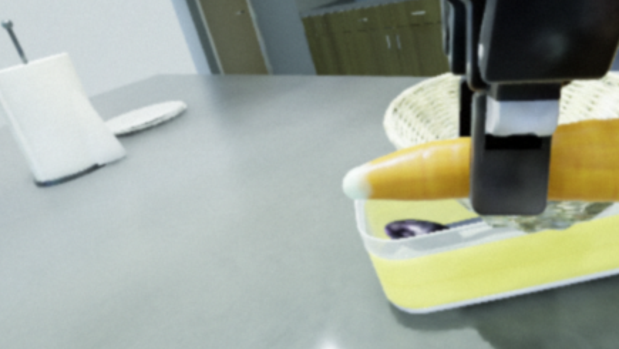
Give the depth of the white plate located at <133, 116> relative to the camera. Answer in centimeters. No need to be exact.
129 cm.
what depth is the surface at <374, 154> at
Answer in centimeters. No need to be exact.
62 cm.
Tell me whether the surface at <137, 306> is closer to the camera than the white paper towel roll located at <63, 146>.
Yes.
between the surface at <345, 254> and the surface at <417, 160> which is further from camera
The surface at <345, 254>.
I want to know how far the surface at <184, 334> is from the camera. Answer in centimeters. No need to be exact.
39 cm.
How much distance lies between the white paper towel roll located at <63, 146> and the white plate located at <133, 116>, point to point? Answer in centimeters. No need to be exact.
42 cm.
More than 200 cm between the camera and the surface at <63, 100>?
No.
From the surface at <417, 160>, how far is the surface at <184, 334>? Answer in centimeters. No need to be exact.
31 cm.
